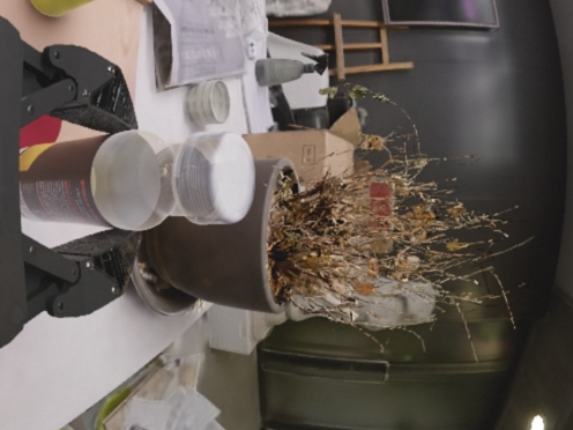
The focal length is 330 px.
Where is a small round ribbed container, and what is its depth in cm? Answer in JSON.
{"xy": [215, 109], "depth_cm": 59.8}
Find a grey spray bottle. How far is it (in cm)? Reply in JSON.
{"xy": [270, 68], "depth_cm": 90.0}
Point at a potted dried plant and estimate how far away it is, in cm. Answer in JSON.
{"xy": [240, 258], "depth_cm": 38.4}
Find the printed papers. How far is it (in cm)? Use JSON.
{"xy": [215, 41], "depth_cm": 64.4}
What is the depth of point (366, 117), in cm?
195.3
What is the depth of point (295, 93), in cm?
181.1
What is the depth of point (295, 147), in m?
0.783
